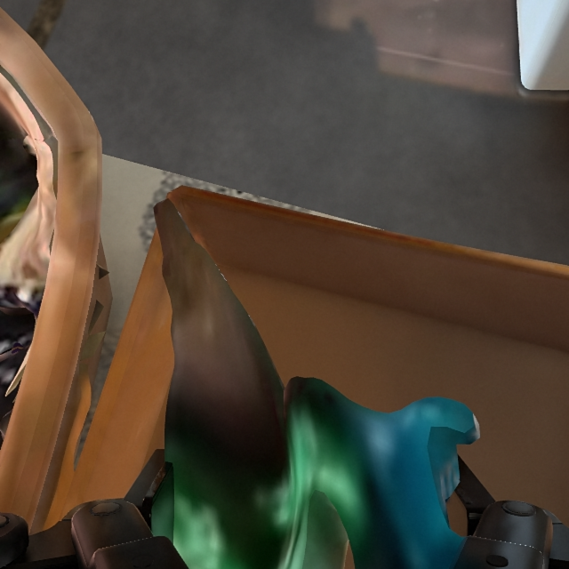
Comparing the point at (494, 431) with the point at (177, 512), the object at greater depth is the point at (494, 431).
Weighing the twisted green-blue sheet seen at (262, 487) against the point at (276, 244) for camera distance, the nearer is the twisted green-blue sheet seen at (262, 487).
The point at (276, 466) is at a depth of 149 mm.
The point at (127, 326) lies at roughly 245 mm from the camera.
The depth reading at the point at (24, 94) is 225 mm.
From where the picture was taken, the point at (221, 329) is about 147 mm away.
